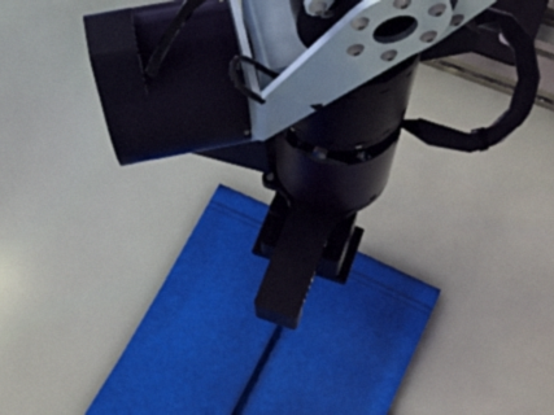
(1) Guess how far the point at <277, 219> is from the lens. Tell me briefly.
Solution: From the lens, the point at <277, 219> is about 38.7cm away.
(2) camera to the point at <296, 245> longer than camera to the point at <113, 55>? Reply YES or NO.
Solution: YES
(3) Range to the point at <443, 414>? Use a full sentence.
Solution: The distance from the camera to the point at <443, 414> is 48.1cm.
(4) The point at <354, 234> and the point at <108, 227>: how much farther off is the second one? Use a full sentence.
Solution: The depth offset of the point at <108, 227> relative to the point at <354, 234> is 13.2cm.
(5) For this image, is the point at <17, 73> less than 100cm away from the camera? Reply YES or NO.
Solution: YES
